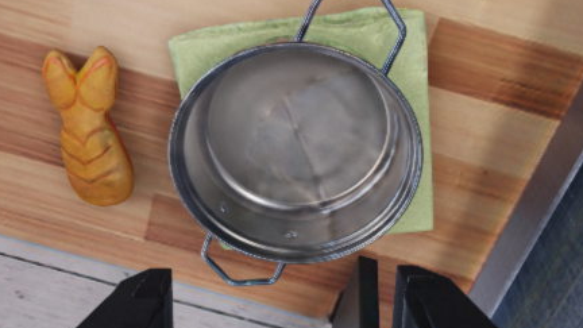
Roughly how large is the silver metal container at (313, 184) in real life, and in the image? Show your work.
Real span ~ 10.1 cm
Edge pixels: (174, 184), (404, 95)
Span in the image = sqrt((404 - 174)**2 + (184 - 95)**2) = 247 px
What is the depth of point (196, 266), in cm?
32.5
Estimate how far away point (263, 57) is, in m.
0.26
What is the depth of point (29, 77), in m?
0.29
